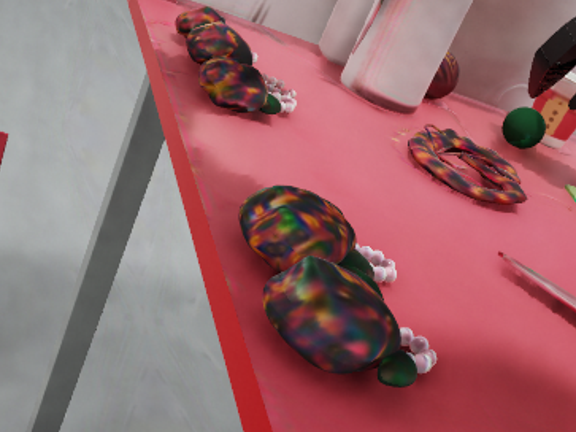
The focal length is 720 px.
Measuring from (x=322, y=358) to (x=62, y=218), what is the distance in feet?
4.848

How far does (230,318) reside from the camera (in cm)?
29.6

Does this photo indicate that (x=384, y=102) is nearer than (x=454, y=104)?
Yes

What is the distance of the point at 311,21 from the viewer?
0.803 m

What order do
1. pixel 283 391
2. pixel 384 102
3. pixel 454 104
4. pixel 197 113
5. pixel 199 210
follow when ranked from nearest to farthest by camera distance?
pixel 283 391, pixel 199 210, pixel 197 113, pixel 384 102, pixel 454 104

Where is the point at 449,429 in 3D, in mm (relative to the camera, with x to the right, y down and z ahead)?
(63, 84, 282)

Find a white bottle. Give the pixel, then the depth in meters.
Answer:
[413, 3], 0.640 meters

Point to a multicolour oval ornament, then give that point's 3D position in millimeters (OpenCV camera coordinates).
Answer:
(288, 232), at (0, 7, 318)

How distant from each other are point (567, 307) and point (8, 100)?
1929 millimetres

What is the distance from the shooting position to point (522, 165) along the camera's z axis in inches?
27.98

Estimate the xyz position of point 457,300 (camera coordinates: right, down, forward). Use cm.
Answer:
(9.1, 4.5, 38.5)

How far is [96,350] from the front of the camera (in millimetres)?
1314

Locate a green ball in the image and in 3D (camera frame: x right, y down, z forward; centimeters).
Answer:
[521, 124], at (24.5, -9.6, 75.1)

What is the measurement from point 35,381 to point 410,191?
0.898 meters

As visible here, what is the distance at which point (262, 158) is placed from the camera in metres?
0.451

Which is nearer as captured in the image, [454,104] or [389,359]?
[389,359]

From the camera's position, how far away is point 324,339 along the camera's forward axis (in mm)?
266

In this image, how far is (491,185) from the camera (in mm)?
606

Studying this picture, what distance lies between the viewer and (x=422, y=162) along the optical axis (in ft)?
1.835

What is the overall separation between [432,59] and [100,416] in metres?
0.830
